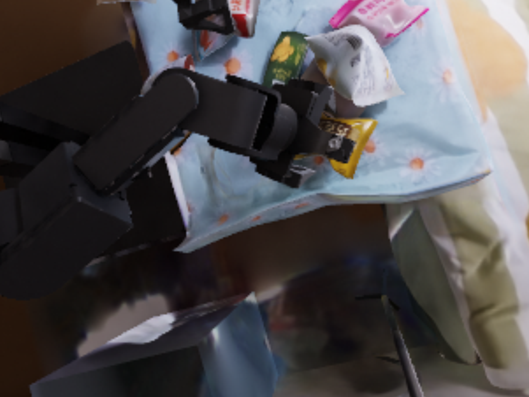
<question>Estimate the camera's range to the pale snack bag near (x=357, y=62).
Options: 25.3 cm | 49.3 cm | 96.0 cm | 187.1 cm</question>
<answer>49.3 cm</answer>
<question>For my lab report, what is the width of the pale snack bag near (x=357, y=62)?
Options: 28.5 cm | 15.1 cm | 4.3 cm | 8.1 cm</question>
<answer>8.1 cm</answer>
